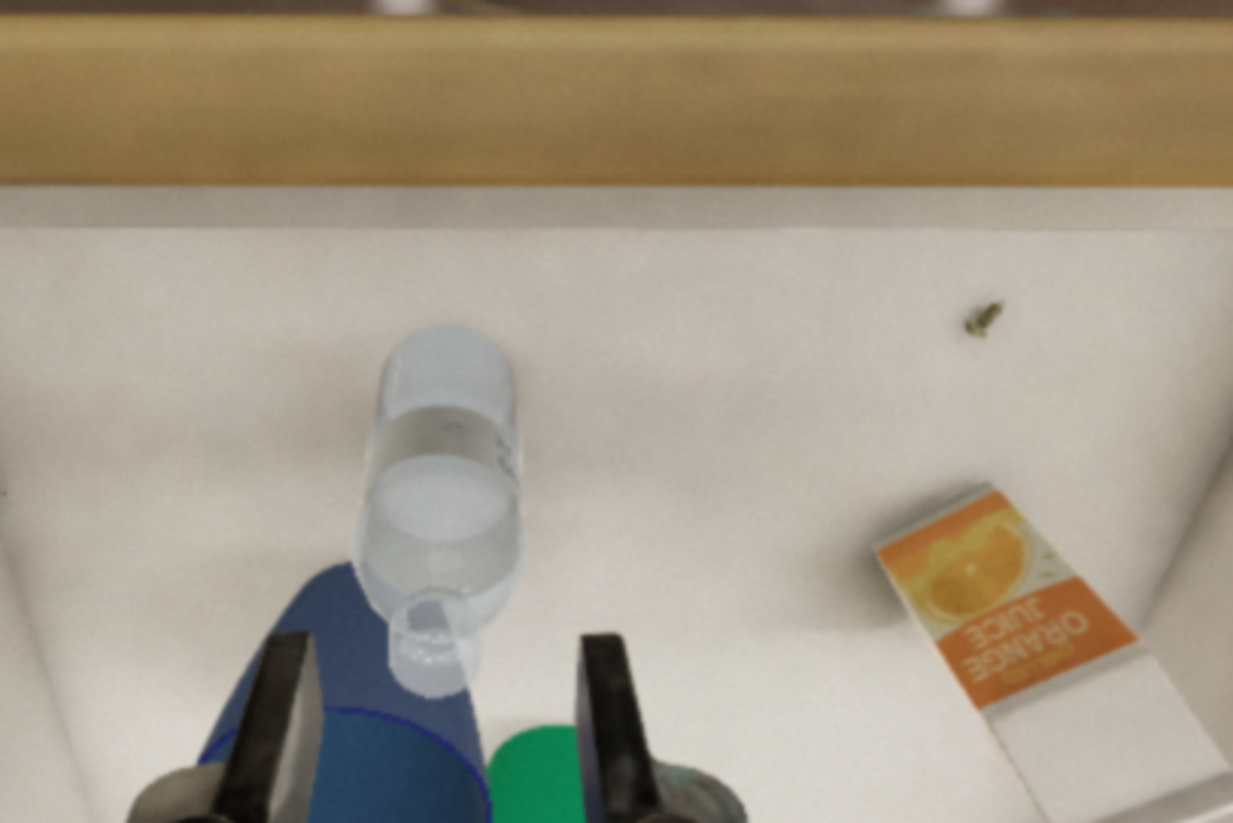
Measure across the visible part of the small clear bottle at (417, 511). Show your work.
Physical size: about 3.3 cm
Edges: (358, 511), (525, 511)
Size in the image = 525 - 358 = 167 px
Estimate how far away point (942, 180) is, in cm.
11.3
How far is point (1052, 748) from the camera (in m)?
0.215
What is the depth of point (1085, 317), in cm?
25.2
